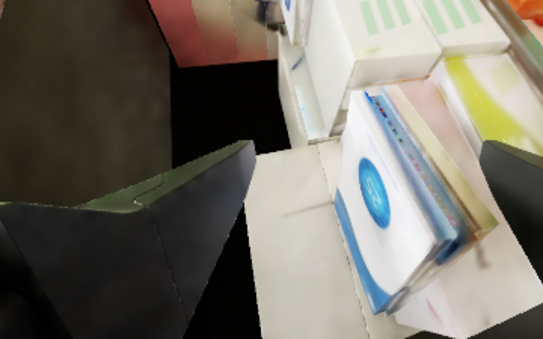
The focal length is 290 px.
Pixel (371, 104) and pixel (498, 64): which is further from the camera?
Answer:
Pixel (498, 64).
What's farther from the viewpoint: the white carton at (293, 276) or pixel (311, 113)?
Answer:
Pixel (311, 113).
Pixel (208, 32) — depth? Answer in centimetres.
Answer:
39 cm.
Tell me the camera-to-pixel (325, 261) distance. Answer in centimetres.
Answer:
25 cm.
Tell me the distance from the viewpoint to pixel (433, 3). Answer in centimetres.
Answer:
19 cm.
